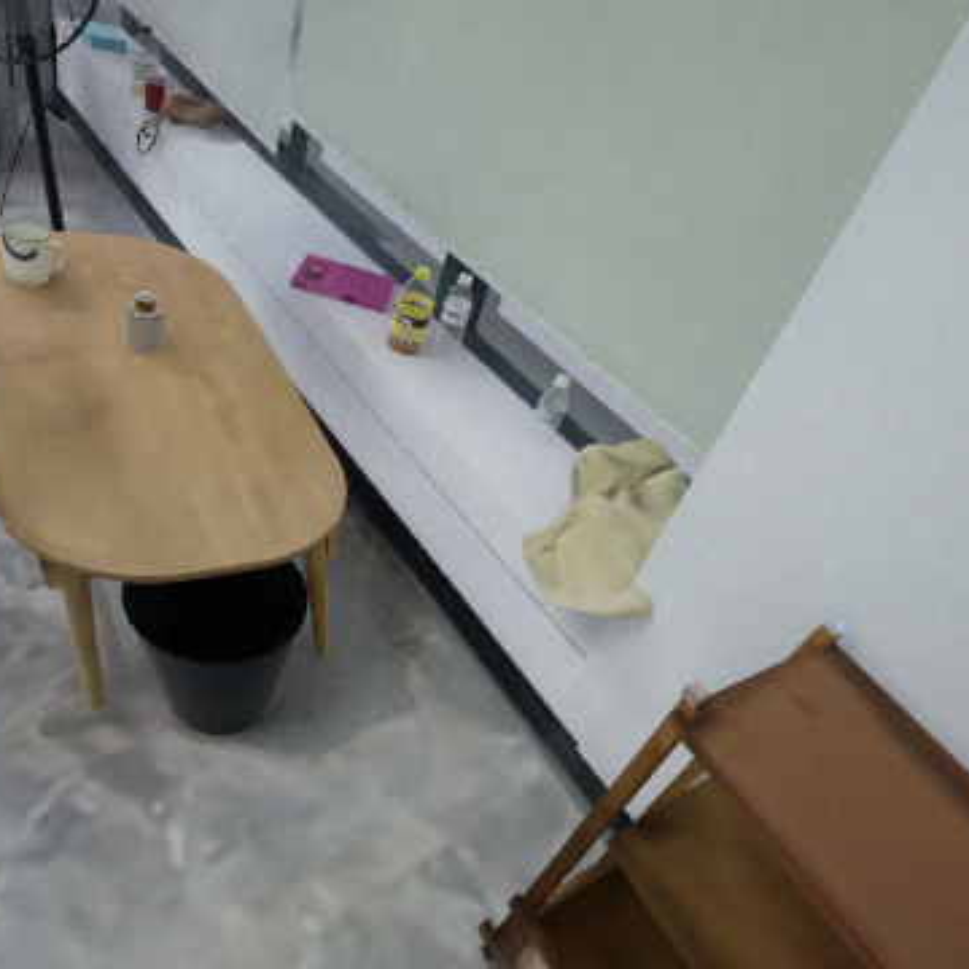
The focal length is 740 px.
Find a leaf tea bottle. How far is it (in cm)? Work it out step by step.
Pixel: (413, 329)
Edges: (403, 354), (423, 266)
Span in pixels = √((423 - 403)² + (354 - 266)²) = 90 px
True span ≈ 20.8 cm
Distance from the camera = focal length · true span / span in pixels = 740 · 20.8 / 90 = 171.0 cm
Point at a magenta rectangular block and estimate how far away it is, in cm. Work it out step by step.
Pixel: (321, 270)
Edges: (296, 269), (392, 296)
Span in pixels = √((392 - 296)² + (296 - 269)²) = 100 px
True span ≈ 25.1 cm
Distance from the camera = focal length · true span / span in pixels = 740 · 25.1 / 100 = 185.7 cm
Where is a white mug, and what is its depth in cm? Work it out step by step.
Pixel: (30, 259)
Edges: (28, 221), (39, 284)
Span in pixels = √((39 - 28)² + (284 - 221)²) = 64 px
True span ≈ 12.2 cm
Distance from the camera = focal length · true span / span in pixels = 740 · 12.2 / 64 = 141.1 cm
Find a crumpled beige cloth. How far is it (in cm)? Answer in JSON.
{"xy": [625, 477], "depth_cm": 134.4}
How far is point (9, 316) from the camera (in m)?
1.33
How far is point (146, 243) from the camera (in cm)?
168.9
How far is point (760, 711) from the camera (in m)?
0.80
